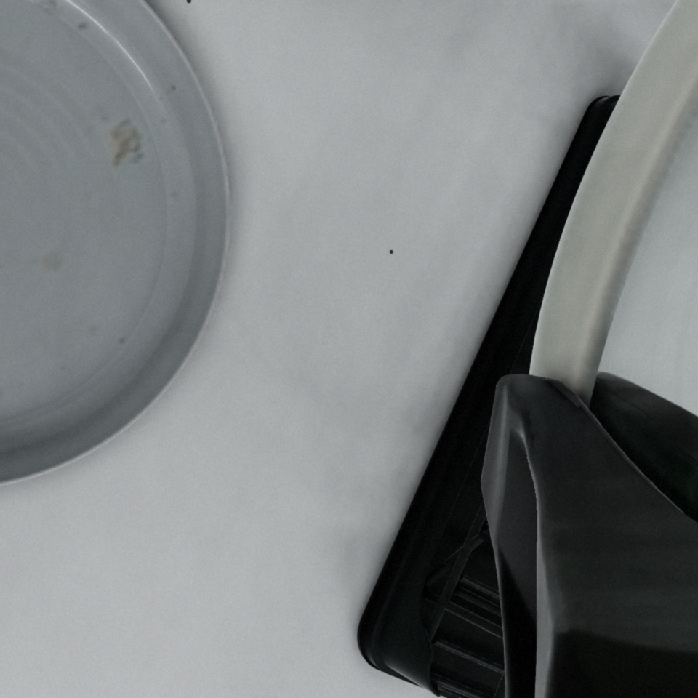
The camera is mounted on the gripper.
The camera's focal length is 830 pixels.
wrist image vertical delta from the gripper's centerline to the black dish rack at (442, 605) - 7.3 in down
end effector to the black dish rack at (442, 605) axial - 6.1 in
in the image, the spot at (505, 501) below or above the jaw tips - below
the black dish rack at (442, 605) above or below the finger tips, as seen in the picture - below
